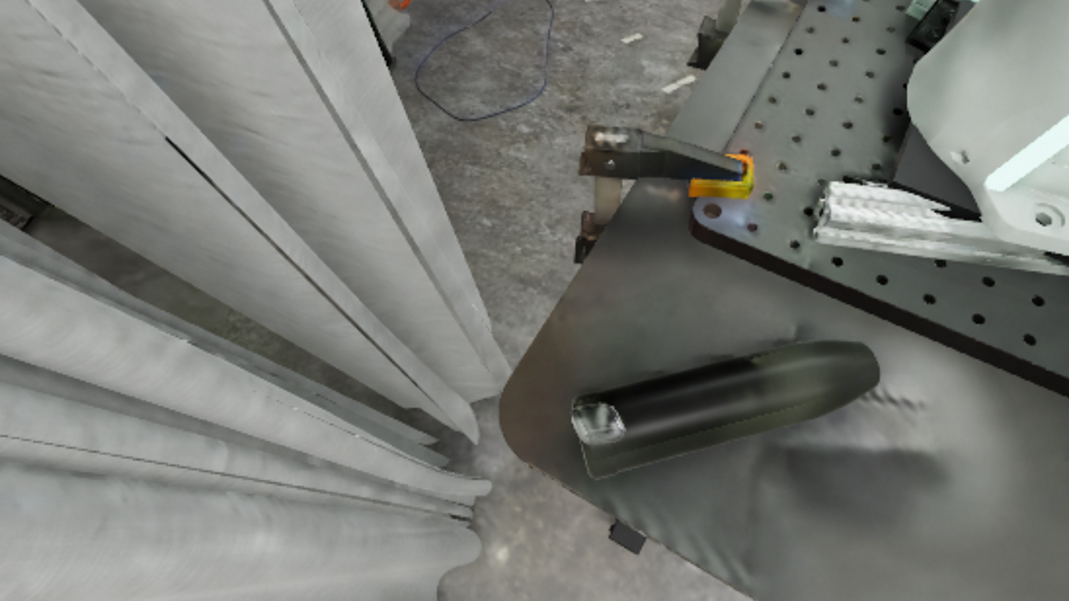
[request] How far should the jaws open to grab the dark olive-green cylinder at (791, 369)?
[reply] 1.5 inches
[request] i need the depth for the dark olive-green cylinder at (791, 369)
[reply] 9.3 inches
